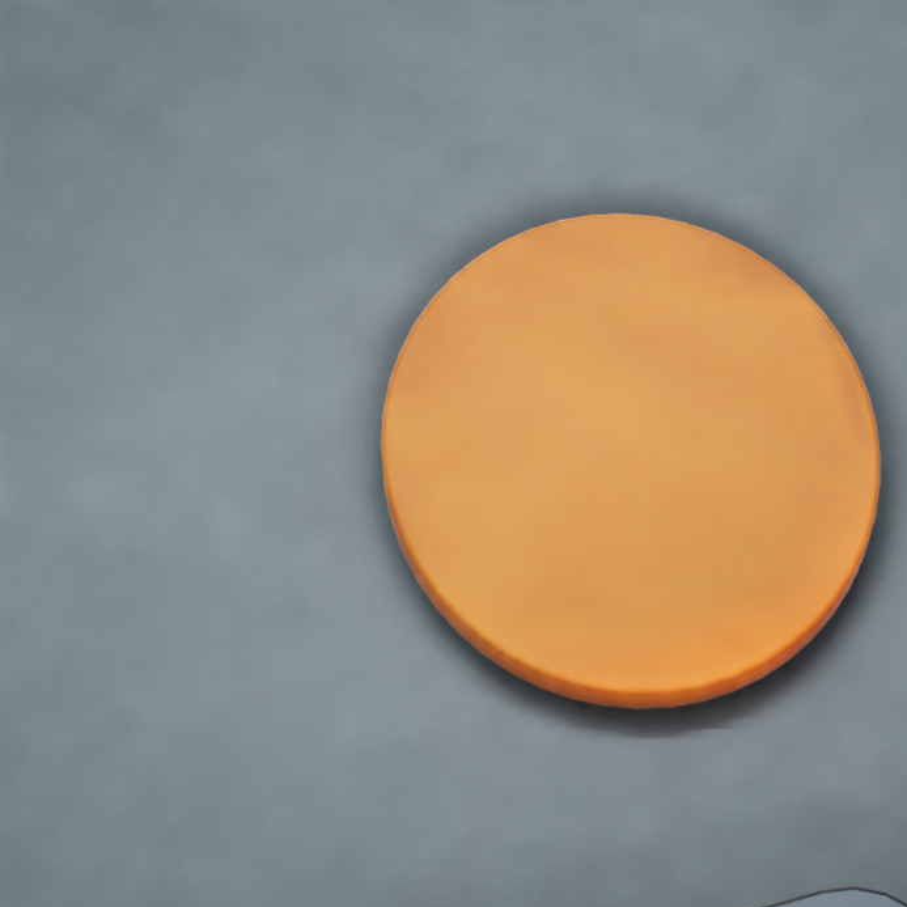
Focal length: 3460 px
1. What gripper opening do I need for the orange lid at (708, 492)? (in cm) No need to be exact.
Best guess: 7 cm.
